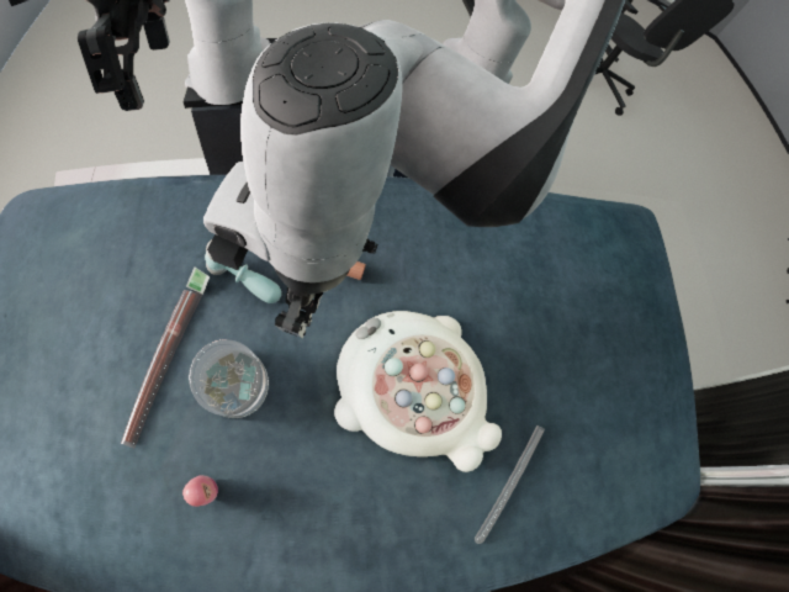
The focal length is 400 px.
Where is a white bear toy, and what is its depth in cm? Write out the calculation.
Pixel: (435, 389)
Endpoints: (337, 361), (486, 402)
Size in pixels = √((486 − 337)² + (402 − 361)²) = 155 px
Actual size ≈ 21.5 cm
Depth = focal length × actual size / size in pixels = 400 × 21.5 / 155 = 55.5 cm
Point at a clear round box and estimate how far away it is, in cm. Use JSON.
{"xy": [231, 365], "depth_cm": 46.8}
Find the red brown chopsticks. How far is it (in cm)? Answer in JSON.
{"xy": [192, 299], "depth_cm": 53.8}
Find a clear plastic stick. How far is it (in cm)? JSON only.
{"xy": [523, 459], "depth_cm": 55.7}
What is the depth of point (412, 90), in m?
0.220
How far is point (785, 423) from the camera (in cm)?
56.9
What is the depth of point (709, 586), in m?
0.382
